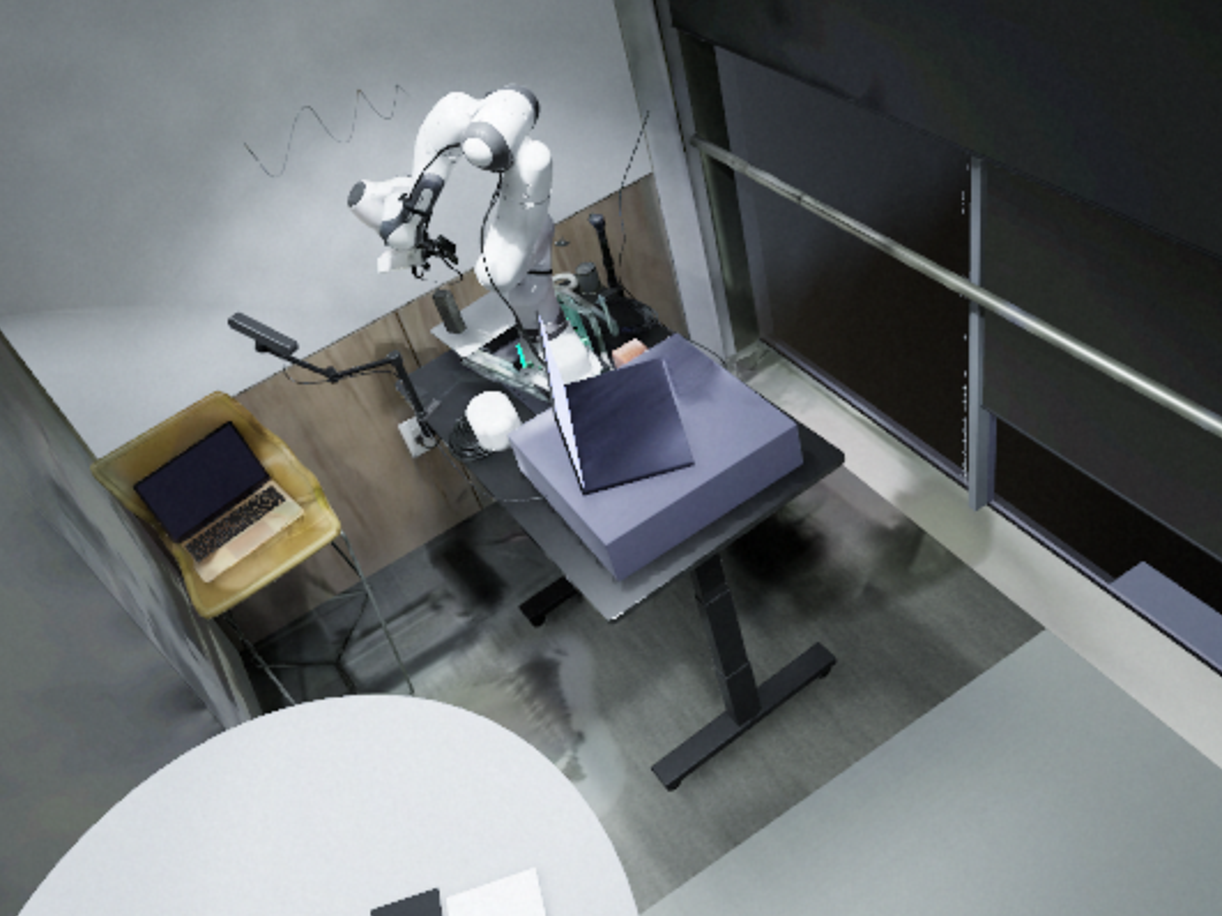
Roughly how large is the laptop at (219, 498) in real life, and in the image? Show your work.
Real span ≈ 31.0 cm
Edge pixels: (168, 536), (263, 467)
Apparent span = √((263 − 168)² + (536 − 467)²) = 117 px
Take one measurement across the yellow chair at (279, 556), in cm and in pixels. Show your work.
Real span ≈ 41.7 cm
Edge pixels: (201, 616), (335, 514)
Apparent span = √((335 − 201)² + (616 − 514)²) = 168 px
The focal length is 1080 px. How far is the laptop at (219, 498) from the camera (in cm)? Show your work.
Distance from the camera = focal length × real span ÷ apparent span = 1080 × 31.0 ÷ 117 = 286.2 cm
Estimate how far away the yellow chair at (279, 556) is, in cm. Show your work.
Distance from the camera = focal length × real span ÷ apparent span = 1080 × 41.7 ÷ 168 = 268.1 cm
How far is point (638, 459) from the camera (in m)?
2.25
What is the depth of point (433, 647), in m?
3.42
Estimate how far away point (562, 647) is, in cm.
329.2
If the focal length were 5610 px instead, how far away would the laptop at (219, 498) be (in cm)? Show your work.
Distance from the camera = focal length × real span ÷ apparent span = 5610 × 31.0 ÷ 117 = 1486.4 cm
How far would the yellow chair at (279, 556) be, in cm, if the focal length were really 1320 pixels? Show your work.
Distance from the camera = focal length × real span ÷ apparent span = 1320 × 41.7 ÷ 168 = 327.6 cm
